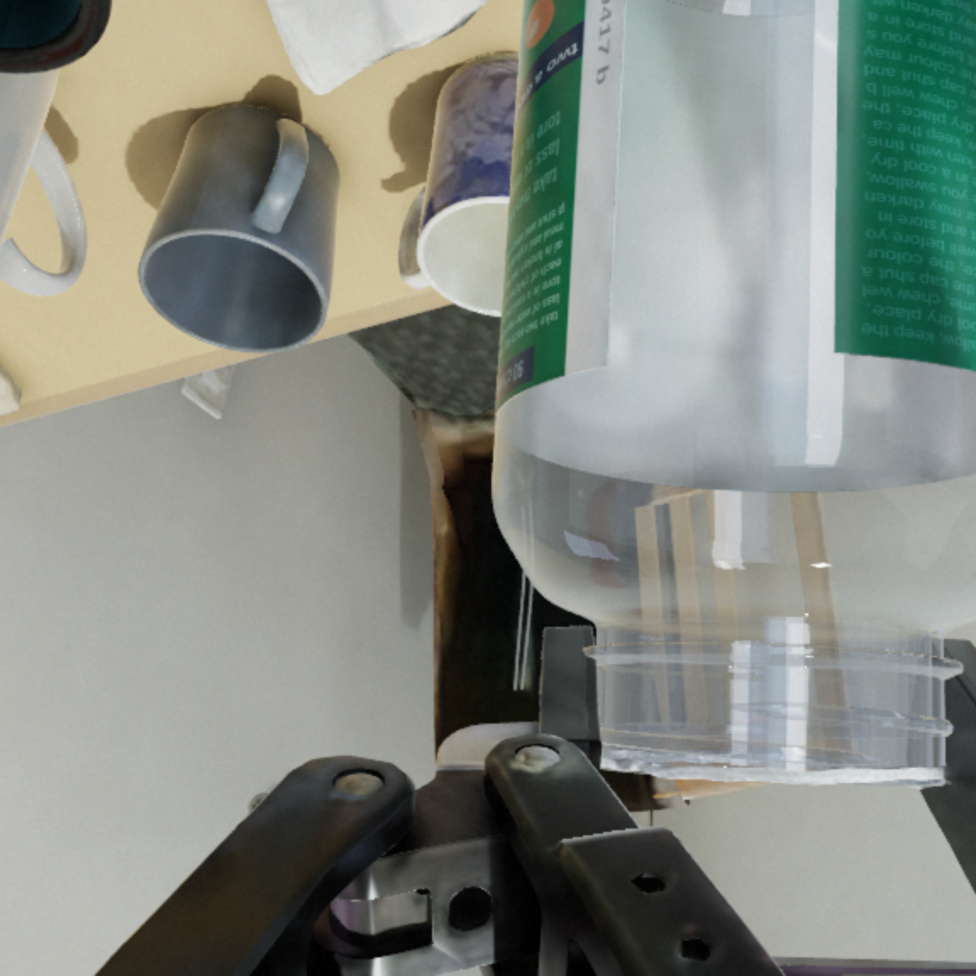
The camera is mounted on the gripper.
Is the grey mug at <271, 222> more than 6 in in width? no
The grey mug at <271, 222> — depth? 0.525 m
